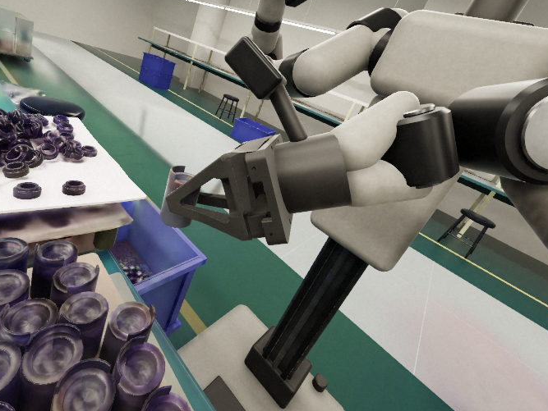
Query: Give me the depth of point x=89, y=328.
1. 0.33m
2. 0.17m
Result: 2. 0.17m
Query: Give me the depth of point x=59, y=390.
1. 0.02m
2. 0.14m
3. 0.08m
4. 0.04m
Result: 2. 0.14m
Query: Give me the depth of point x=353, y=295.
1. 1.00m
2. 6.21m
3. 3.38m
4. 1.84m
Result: 4. 1.84m
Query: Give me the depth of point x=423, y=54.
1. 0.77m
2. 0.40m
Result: 2. 0.40m
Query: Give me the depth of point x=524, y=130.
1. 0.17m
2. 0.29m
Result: 1. 0.17m
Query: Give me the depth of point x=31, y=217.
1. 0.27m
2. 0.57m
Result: 1. 0.27m
